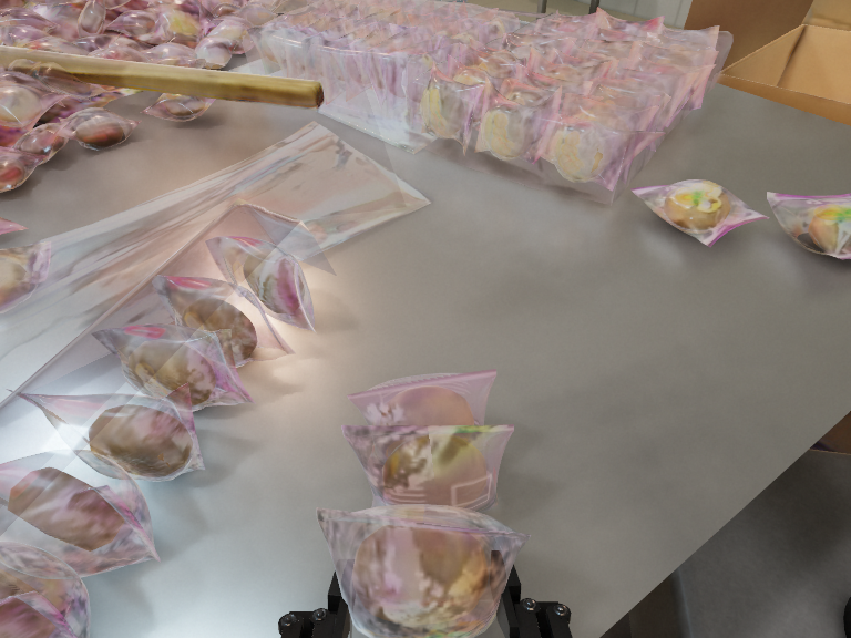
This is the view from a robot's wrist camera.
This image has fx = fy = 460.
What's the left-right and up-down distance between where the gripper is pointing and the loose snack packet at (720, 209) in centimetres? Tell me briefly. Just 25.4 centimeters to the right and 15.7 centimeters up.
What forward advance puts the fingertips level with the loose snack packet at (720, 209) in centimetres? Answer in a sentence. The loose snack packet at (720, 209) is 22.8 centimeters ahead.
